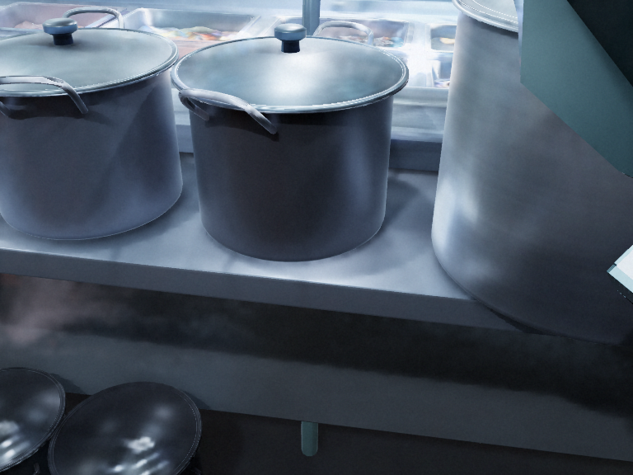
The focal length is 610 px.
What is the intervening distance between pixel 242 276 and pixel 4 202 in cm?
32.5

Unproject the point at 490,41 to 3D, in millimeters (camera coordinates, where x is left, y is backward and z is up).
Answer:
(-159, -557, 178)

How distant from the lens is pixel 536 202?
22.44 inches

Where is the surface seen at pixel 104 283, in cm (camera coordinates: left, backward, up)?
(26.3, -75.8, -5.7)

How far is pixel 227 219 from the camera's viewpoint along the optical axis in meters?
0.728

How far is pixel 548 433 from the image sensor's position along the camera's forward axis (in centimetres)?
124.8

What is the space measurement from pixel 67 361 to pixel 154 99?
0.824m

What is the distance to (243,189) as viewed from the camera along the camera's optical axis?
69.2 cm

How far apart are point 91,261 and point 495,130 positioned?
49.3 cm

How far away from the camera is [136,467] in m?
1.107

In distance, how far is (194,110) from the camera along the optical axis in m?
0.648

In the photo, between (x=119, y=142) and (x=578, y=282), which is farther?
(x=119, y=142)

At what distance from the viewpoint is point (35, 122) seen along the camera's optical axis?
0.689m

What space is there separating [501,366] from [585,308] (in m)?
0.616

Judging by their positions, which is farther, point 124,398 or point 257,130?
point 124,398

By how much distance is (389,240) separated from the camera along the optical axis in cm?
78.6

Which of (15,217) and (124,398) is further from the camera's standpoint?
(124,398)
